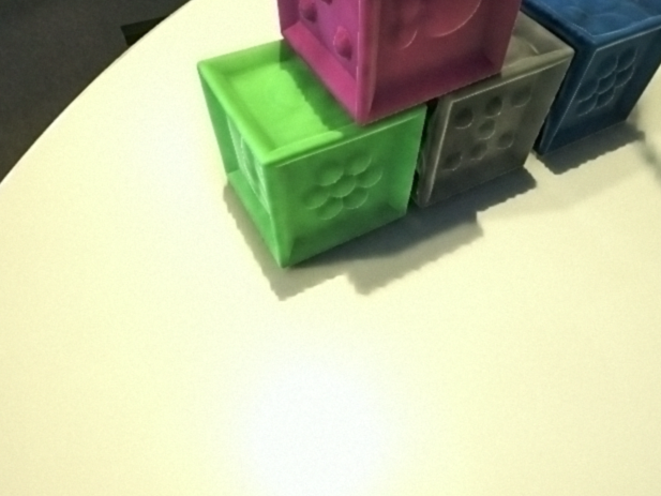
(1) Determine whether pixel (300,253) is positioned farther from the camera than pixel (480,70).
[a] Yes
[b] No
Solution: a
(2) how far apart pixel (224,479) and pixel (499,316)
[a] 9.8 centimetres
[b] 6.6 centimetres
Solution: a
(3) From this vantage point, how far off is pixel (362,270)?
[a] 8.2 centimetres
[b] 17.3 centimetres
Solution: b
(4) What's the spatial distance between pixel (480,70) and pixel (90,344)?
[a] 14.8 centimetres
[b] 7.4 centimetres
Solution: a
(5) Does pixel (224,479) lie farther from the camera than pixel (499,316)?
[a] No
[b] Yes
Solution: a
(6) How far away from the viewer does pixel (90,344) sit?
[a] 8.1 centimetres
[b] 15.6 centimetres
[c] 30.3 centimetres
Solution: b
